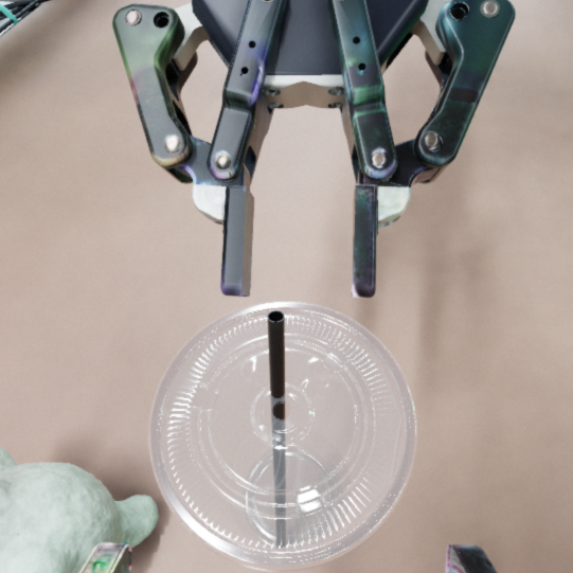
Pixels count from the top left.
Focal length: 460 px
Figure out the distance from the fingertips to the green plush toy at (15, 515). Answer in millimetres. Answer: The gap between the jaw tips and the green plush toy at (15, 515) is about 163 mm.
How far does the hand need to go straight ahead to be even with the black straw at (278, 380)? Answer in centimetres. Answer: In the pointing direction, the distance still to close between the jaws and the black straw at (278, 380) is 5.8 cm.
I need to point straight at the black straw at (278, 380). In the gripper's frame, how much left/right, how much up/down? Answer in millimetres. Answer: The alignment correction needed for the black straw at (278, 380) in the gripper frame is 5 mm left and 28 mm up.
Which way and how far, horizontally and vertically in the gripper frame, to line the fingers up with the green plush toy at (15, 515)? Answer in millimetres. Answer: The sideways and vertical offset from the gripper's axis to the green plush toy at (15, 515) is 126 mm left and 47 mm down.
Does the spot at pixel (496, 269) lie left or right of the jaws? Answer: To grasp the spot at pixel (496, 269), the jaws have to slide right.
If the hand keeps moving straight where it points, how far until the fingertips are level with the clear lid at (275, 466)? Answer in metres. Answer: Looking down the gripper's axis, the fingertips are behind the clear lid at (275, 466) by 0.047 m.
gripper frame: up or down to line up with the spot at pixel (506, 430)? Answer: To aim directly at the spot at pixel (506, 430), the end effector must shift, in its own frame, down.
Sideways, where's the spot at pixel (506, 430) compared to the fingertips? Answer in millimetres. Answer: The left/right displacement of the spot at pixel (506, 430) relative to the tool tip is 147 mm right.
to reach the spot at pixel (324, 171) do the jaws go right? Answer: Yes.
